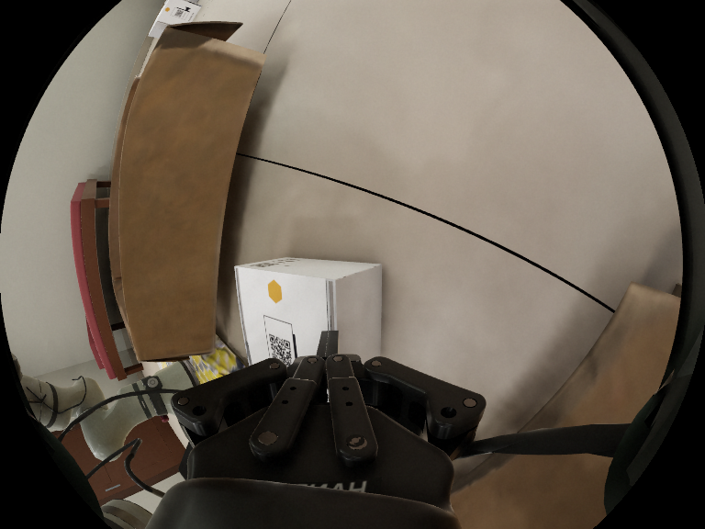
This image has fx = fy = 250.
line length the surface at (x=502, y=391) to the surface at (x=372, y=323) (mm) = 141
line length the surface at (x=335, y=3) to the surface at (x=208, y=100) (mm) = 217
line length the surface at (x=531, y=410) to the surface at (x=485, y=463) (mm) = 68
